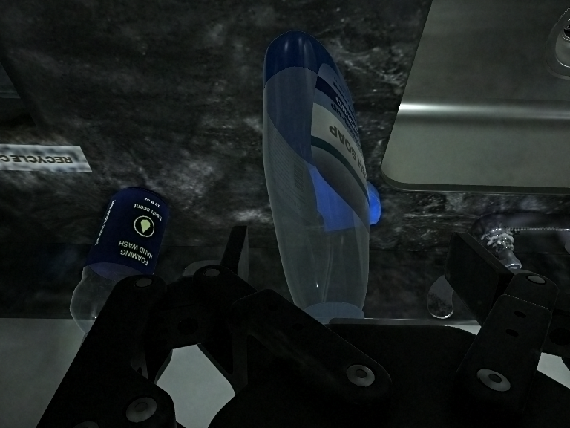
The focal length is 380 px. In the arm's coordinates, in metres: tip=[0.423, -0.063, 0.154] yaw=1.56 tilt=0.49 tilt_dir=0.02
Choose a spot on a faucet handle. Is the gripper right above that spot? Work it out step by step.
Faucet handle: at (436, 302)
Going straight down, the gripper lands at: (332, 146)
Gap right in the picture ≈ 0.157 m
Gap up in the picture ≈ -0.261 m
Picture right, in the arm's axes = (cos(yaw), sin(yaw)) = (cos(1.56), sin(1.56)) = (0.011, 1.000)
Picture up, in the arm's axes = (-sin(yaw), cos(yaw)) = (-1.000, 0.011)
Move = gap right × picture right + gap up × picture up = 0.157 × (0.011, 1.000) + (-0.261) × (-1.000, 0.011) = (0.263, 0.154) m
Goal = tip + move = (0.423, -0.063) + (0.263, 0.154) = (0.686, 0.091) m
Distance to move = √(0.263² + 0.154²) = 0.305 m
Lined up (within 0.02 m)? 0.305 ≥ 0.02, so no
